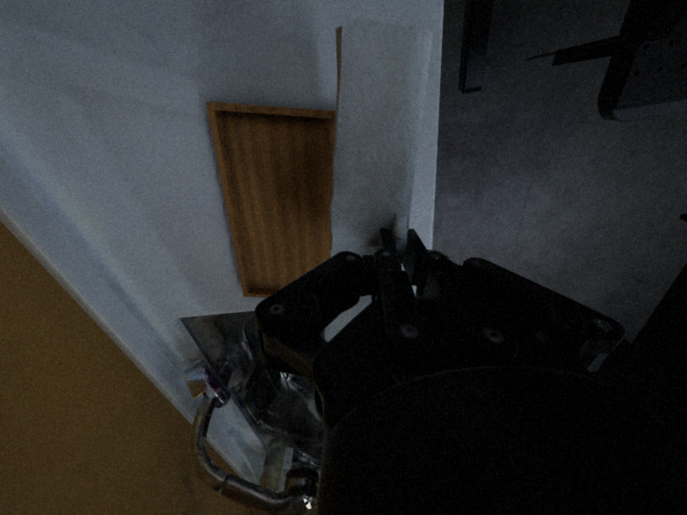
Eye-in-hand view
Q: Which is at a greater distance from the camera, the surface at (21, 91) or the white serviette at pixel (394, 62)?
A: The surface at (21, 91)
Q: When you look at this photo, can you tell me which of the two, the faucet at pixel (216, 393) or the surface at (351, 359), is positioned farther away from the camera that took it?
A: The faucet at pixel (216, 393)
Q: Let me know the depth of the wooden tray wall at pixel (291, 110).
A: 11.7 in
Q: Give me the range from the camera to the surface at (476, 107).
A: 40.9 in
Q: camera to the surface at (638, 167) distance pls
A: 45.2 in
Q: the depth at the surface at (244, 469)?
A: 33.6 in
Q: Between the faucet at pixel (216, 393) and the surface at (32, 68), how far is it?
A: 23.6 in
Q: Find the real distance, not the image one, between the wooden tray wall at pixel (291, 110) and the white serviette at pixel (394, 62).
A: 8.4 in
